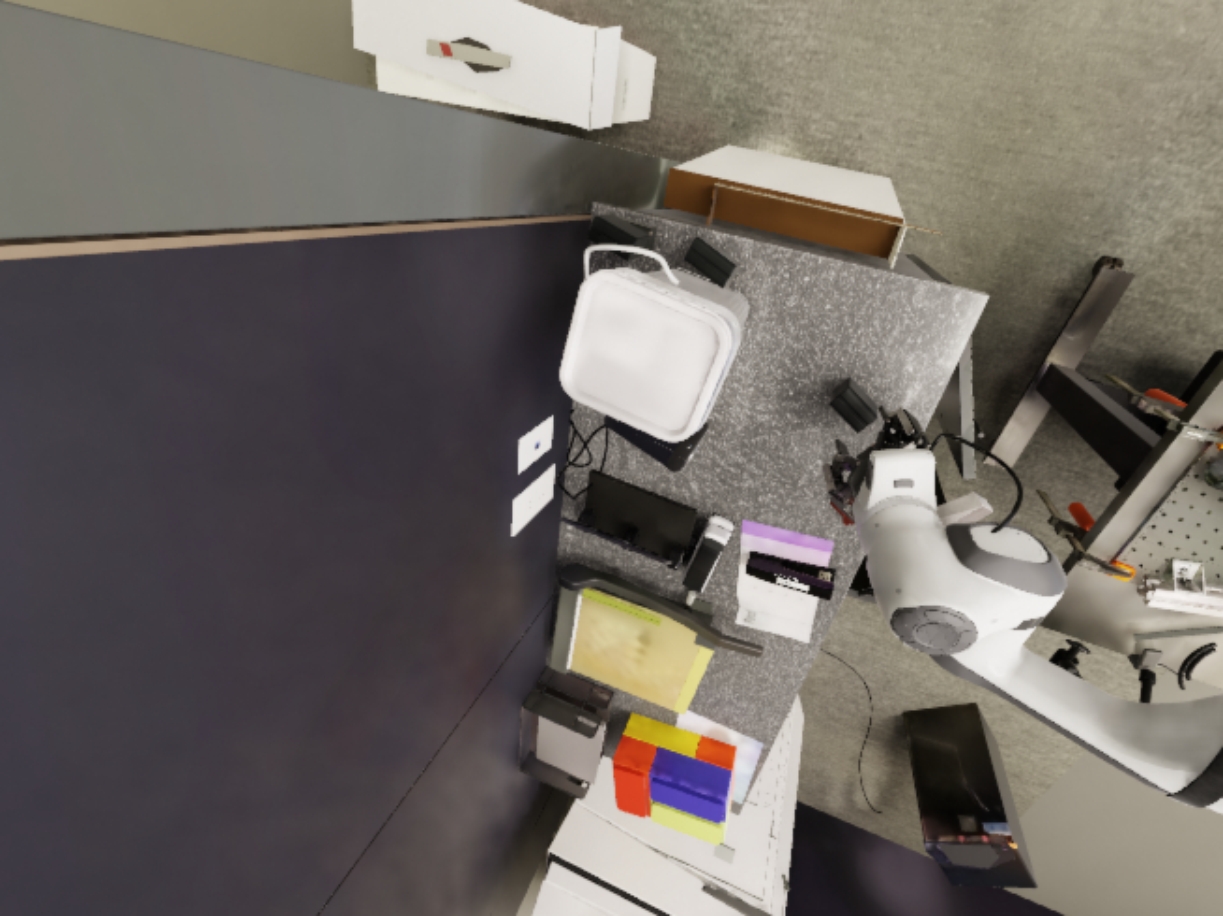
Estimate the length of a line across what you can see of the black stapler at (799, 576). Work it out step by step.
Physical size ~ 16.5 cm
Endpoints: (746, 563), (833, 585)
Apparent size = sqrt((833 - 746)**2 + (585 - 563)**2) = 90 px
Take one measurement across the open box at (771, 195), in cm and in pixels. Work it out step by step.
Physical size ~ 53.0 cm
Endpoints: (669, 172), (942, 234)
Apparent size = sqrt((942 - 669)**2 + (234 - 172)**2) = 280 px
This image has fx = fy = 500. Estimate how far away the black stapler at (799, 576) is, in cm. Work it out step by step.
Distance from the camera = focal length * physical size / apparent size = 500 * 16.5 / 90 = 91.7 cm
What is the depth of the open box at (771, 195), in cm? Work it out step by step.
Distance from the camera = focal length * physical size / apparent size = 500 * 53.0 / 280 = 94.6 cm
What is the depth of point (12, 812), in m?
0.320
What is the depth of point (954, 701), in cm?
207.6
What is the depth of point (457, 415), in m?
0.643
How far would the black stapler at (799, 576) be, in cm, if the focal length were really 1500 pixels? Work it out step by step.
Distance from the camera = focal length * physical size / apparent size = 1500 * 16.5 / 90 = 275.0 cm
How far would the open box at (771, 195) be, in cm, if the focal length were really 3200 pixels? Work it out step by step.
Distance from the camera = focal length * physical size / apparent size = 3200 * 53.0 / 280 = 605.7 cm
